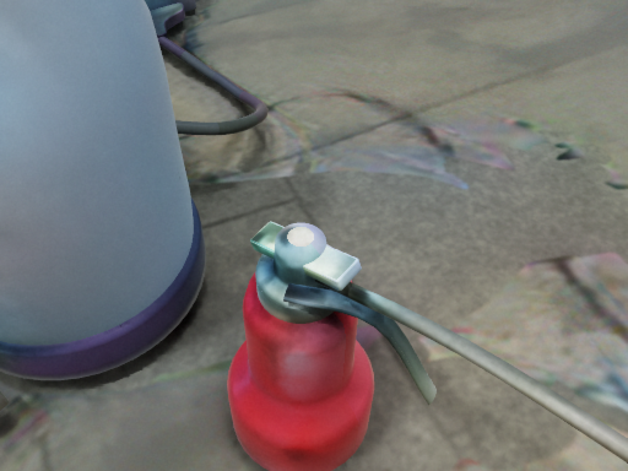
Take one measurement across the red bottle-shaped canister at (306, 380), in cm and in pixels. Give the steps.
Actual size ≈ 7.2 cm
Edge pixels: (230, 365), (372, 394)
Size in the image = √((372 - 230)² + (394 - 365)²) = 145 px
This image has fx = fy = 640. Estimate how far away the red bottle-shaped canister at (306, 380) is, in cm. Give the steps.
Depth = focal length × actual size / size in the image = 640 × 7.2 / 145 = 31.8 cm
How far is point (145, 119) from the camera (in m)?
0.280
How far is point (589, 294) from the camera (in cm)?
40.2
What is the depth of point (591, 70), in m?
0.562
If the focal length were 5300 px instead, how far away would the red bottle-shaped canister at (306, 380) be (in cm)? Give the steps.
Depth = focal length × actual size / size in the image = 5300 × 7.2 / 145 = 263.2 cm
